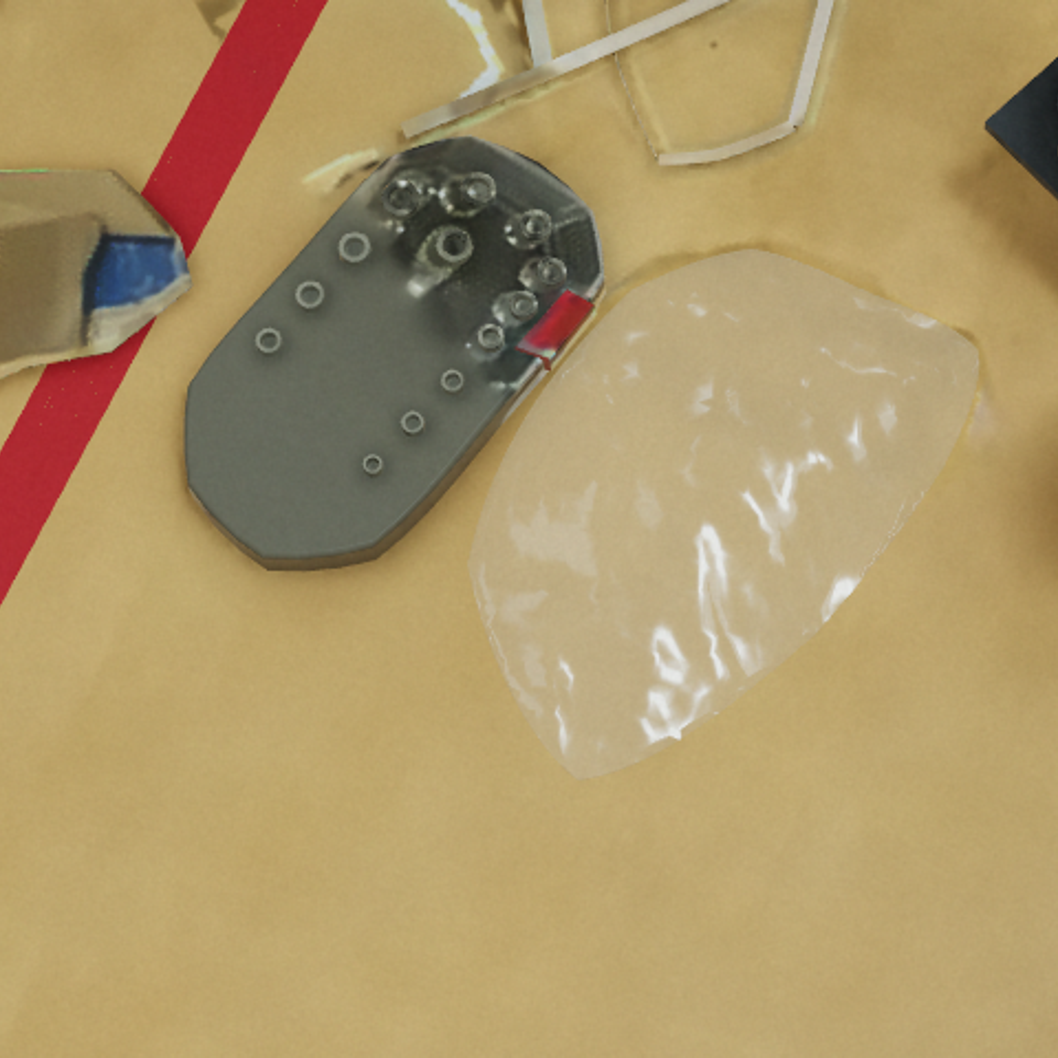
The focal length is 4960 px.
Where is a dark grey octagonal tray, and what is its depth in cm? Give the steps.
Location: (296, 419)
Opposite edges: (225, 537), (550, 172)
Span in the image = √((550 - 225)² + (537 - 172)²) = 489 px
True span ≈ 32.7 cm
Distance from the camera = focal length × true span / span in the image = 4960 × 32.7 / 489 = 331.7 cm
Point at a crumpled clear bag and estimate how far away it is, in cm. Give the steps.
Location: (708, 386)
Opposite edges: (520, 711), (858, 288)
Span in the image = √((858 - 520)² + (711 - 288)²) = 541 px
True span ≈ 36.2 cm
Distance from the camera = focal length × true span / span in the image = 4960 × 36.2 / 541 = 331.9 cm
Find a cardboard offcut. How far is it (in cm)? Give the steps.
Location: (89, 247)
Opposite edges: (6, 169), (64, 361)
Span in the image = √((64 - 6)² + (361 - 169)²) = 201 px
True span ≈ 14.0 cm
Distance from the camera = focal length × true span / span in the image = 4960 × 14.0 / 201 = 345.5 cm
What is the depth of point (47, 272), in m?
3.313
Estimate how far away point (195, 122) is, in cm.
335.1
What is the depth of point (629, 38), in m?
3.322
